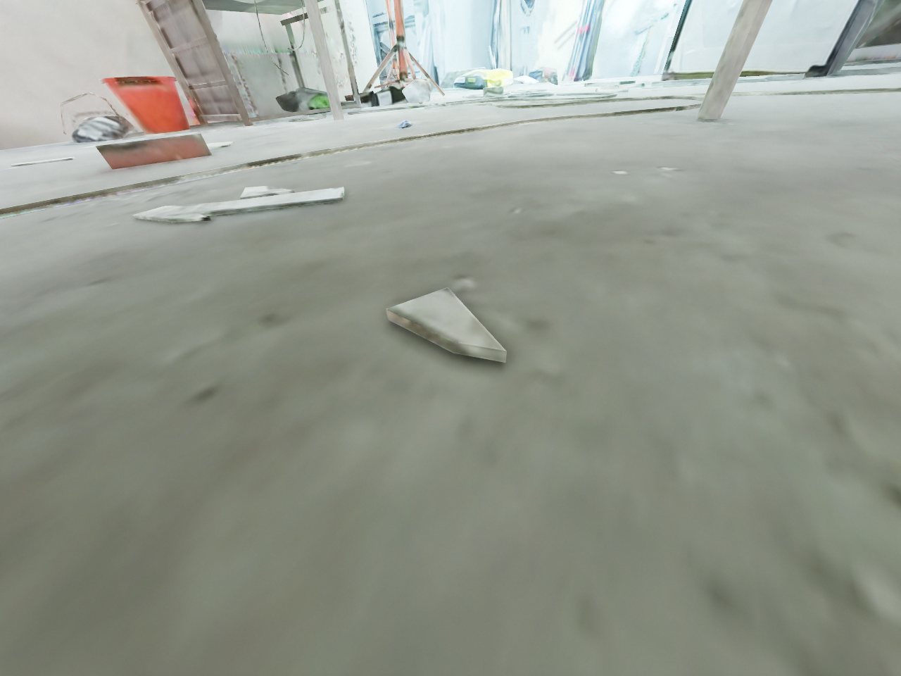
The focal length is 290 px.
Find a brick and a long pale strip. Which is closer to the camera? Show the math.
Brick: pixel (167, 145), depth ≈ 63.5 cm
Long pale strip: pixel (280, 201), depth ≈ 33.8 cm
Comparison: 33.8 < 63.5
Closer: long pale strip
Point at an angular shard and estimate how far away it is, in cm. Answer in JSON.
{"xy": [427, 311], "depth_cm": 15.1}
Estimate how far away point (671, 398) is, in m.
0.113
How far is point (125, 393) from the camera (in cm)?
13.3
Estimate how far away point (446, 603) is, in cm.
7.3
